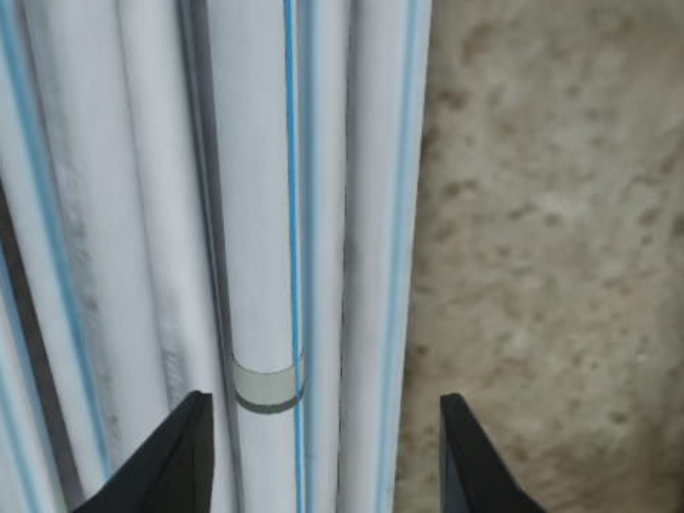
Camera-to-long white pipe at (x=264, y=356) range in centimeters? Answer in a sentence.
The image puts the long white pipe at (x=264, y=356) at a depth of 20.0 centimetres.

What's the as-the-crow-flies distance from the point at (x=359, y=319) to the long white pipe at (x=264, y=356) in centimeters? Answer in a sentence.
A straight line from the point at (x=359, y=319) to the long white pipe at (x=264, y=356) would be 2.7 centimetres long.

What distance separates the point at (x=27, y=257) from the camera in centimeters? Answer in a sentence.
The image puts the point at (x=27, y=257) at a depth of 19.5 centimetres.

